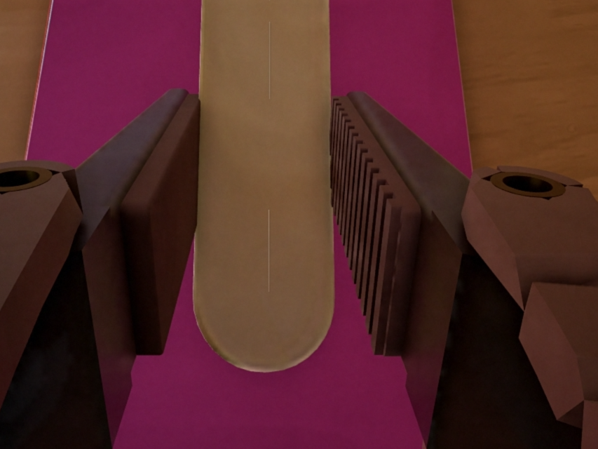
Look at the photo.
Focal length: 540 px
How much distance separates the camera from the wooden spatula at pixel (246, 70)? Around 0.105 metres.
In terms of distance from the camera, by what margin does the spot at (344, 286) exceed the spot at (207, 306)? Around 0.070 metres.
How far into the scene is the spot at (323, 182), counting from the camera? Around 0.107 metres.
Tell me the distance from the camera to the spot at (256, 242). Around 0.099 metres.
How much more distant from the viewpoint is the spot at (265, 231) than the spot at (170, 217)? Around 0.033 metres.
In this picture, how far from the camera is the spot at (285, 283)? Around 0.100 metres.
